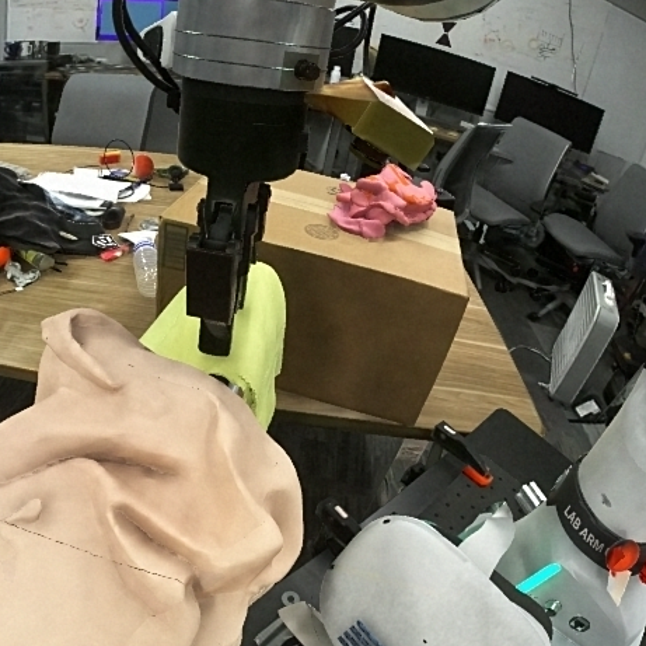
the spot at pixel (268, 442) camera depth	23 cm.
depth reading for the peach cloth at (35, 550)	17 cm.
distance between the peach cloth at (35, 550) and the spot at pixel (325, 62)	28 cm.
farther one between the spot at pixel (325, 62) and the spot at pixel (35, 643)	The spot at pixel (325, 62).
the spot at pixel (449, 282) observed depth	71 cm.
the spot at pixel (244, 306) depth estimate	39 cm.
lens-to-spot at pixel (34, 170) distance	143 cm.
